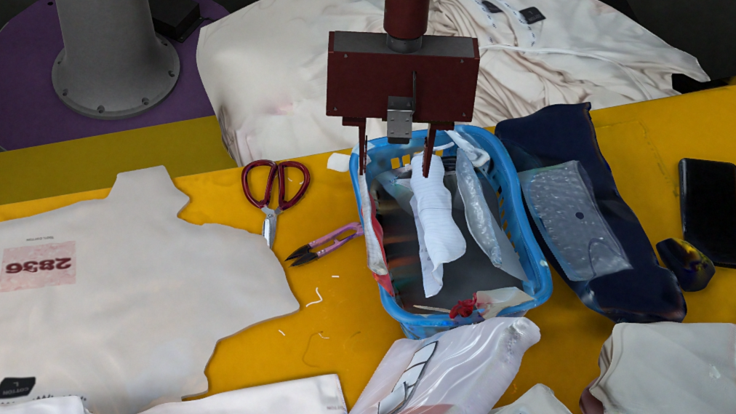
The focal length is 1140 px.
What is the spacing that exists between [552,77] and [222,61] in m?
0.568

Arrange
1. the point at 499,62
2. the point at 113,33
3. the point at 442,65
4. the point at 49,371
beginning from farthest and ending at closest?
the point at 113,33, the point at 499,62, the point at 49,371, the point at 442,65

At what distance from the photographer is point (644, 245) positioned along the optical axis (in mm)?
1442

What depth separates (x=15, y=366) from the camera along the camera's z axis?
137.7 centimetres

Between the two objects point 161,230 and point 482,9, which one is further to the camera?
point 482,9

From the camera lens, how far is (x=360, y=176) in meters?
1.433

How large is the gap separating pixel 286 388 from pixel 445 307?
8.48 inches

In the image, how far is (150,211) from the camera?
1.525m

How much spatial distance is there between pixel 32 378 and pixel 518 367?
1.916ft

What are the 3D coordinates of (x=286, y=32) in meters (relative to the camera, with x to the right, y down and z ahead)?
(-0.146, -0.311, 2.035)

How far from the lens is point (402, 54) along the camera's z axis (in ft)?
3.954

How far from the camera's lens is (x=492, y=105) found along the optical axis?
1.943m

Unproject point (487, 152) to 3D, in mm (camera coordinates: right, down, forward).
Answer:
(158, -72, 1511)

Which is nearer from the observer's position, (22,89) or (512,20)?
(512,20)

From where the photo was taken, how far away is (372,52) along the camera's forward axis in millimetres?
1206

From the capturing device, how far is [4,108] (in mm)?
2230

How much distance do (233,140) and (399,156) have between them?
1.679ft
